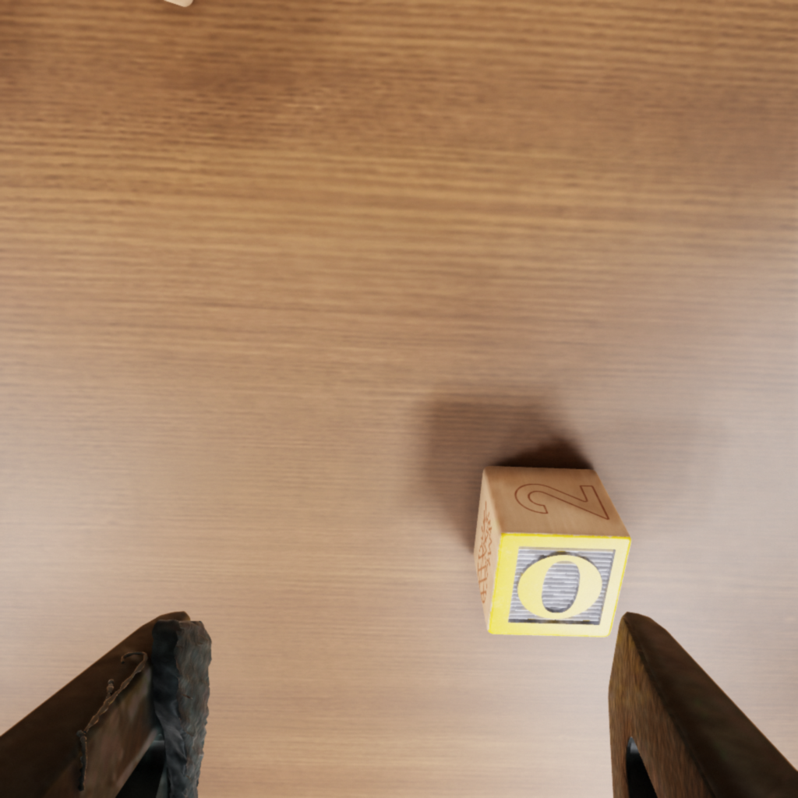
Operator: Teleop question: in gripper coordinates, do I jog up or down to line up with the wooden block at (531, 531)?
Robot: down
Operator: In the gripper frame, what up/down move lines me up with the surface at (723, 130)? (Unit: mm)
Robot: up: 58 mm
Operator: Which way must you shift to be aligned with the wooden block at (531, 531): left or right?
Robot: right
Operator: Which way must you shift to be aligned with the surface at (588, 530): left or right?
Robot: right
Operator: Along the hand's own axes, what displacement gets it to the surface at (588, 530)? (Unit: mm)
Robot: right: 41 mm, down: 24 mm and forward: 63 mm
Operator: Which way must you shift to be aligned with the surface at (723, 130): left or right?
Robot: right
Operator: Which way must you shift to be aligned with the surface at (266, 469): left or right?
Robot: left
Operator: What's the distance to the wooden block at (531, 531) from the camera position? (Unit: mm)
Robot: 159 mm
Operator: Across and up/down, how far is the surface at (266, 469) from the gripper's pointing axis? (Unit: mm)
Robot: left: 37 mm and down: 25 mm
